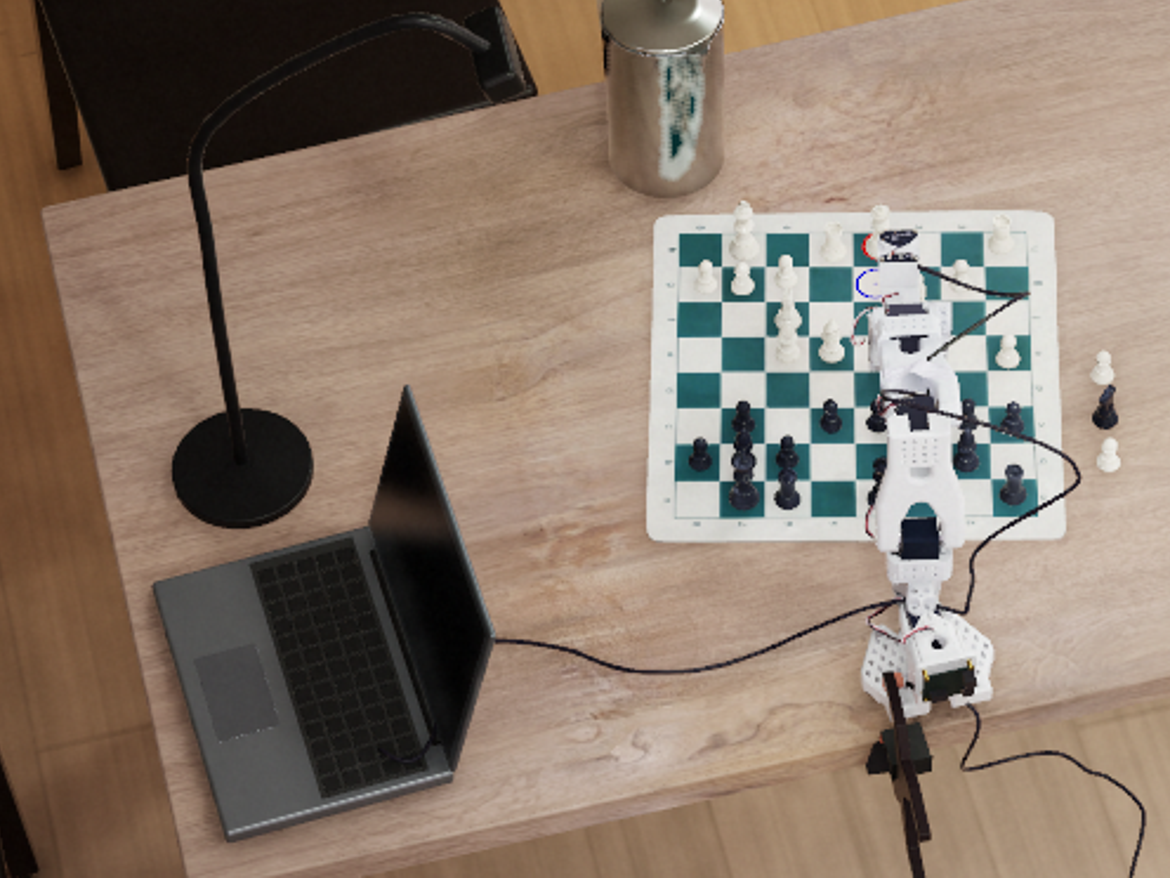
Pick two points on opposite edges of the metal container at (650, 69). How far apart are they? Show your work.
Real span ~ 10.4 cm
Edge pixels: (604, 73), (723, 63)
Span in pixels = sqrt((723 - 604)**2 + (73 - 63)**2) = 119 px
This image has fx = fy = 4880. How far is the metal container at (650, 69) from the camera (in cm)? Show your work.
Distance = focal length * real span / span in pixels = 4880 * 10.4 / 119 = 426.5 cm
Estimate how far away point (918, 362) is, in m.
3.907
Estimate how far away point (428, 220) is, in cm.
431.4
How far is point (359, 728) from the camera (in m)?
3.956
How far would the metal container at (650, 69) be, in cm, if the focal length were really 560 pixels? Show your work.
Distance = focal length * real span / span in pixels = 560 * 10.4 / 119 = 48.9 cm
